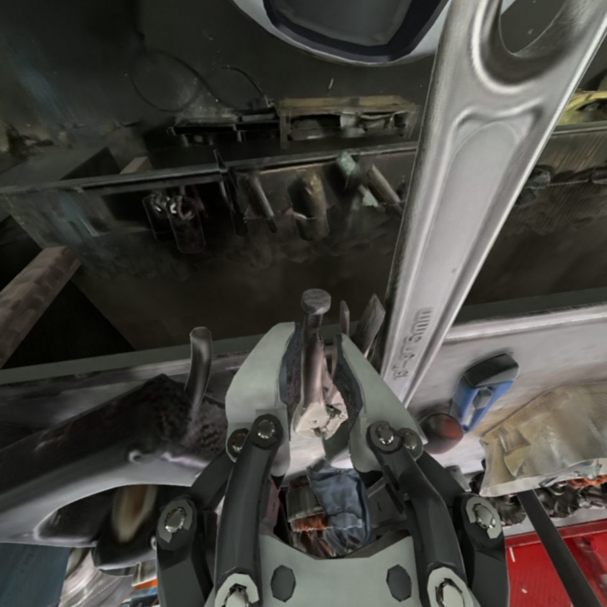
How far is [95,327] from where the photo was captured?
0.608 m

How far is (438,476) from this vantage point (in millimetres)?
85

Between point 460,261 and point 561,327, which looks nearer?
point 460,261

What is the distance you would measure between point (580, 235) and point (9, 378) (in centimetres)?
94.1

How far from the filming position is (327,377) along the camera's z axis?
0.154 m

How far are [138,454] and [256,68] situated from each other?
878 mm

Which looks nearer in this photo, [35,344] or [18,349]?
[18,349]

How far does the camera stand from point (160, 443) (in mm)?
96

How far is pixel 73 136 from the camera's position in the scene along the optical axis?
705 millimetres

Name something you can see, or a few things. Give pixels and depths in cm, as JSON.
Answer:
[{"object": "blue utility knife", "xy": [480, 384], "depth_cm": 19.0}, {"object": "silver adjustable wrench", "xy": [469, 194], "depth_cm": 8.4}]

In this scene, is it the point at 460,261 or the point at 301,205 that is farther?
the point at 301,205

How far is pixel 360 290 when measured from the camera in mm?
614

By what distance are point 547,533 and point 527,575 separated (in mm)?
351

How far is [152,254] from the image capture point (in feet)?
1.536

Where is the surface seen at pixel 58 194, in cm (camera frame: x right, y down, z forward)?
(-37.1, -16.5, 37.4)

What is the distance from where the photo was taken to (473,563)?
67 millimetres

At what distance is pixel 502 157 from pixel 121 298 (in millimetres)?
637

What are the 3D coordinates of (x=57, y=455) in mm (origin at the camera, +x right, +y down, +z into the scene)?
(-103, 63, 106)
